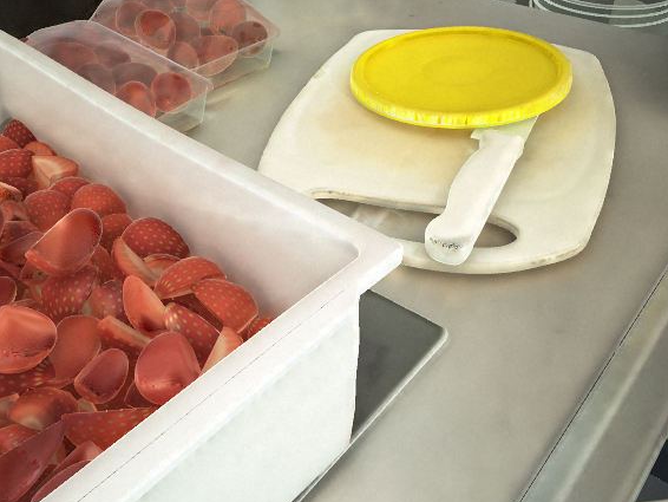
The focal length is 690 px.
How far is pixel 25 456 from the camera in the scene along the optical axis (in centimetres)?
22.1

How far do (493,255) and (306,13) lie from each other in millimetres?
398

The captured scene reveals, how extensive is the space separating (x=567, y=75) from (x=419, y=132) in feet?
0.391

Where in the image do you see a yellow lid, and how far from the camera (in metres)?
(408, 75), 0.527 metres

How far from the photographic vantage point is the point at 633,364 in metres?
0.315

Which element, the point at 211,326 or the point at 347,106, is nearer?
the point at 211,326

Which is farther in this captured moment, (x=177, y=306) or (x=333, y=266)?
(x=177, y=306)

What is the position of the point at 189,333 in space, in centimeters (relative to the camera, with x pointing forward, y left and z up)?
(26.6, 5.6, -3.2)

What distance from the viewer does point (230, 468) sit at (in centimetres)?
21.3

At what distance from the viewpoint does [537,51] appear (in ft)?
1.784

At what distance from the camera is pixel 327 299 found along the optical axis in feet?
0.661

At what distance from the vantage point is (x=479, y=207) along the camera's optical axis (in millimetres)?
379

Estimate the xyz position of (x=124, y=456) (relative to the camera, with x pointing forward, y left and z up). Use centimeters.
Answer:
(16.2, 5.0, -4.9)

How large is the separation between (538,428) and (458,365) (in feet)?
0.152

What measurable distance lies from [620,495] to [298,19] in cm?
53.0

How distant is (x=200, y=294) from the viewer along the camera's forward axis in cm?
27.6

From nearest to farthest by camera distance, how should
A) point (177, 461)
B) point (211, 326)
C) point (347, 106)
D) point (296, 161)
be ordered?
1. point (177, 461)
2. point (211, 326)
3. point (296, 161)
4. point (347, 106)

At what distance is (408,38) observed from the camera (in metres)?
0.580
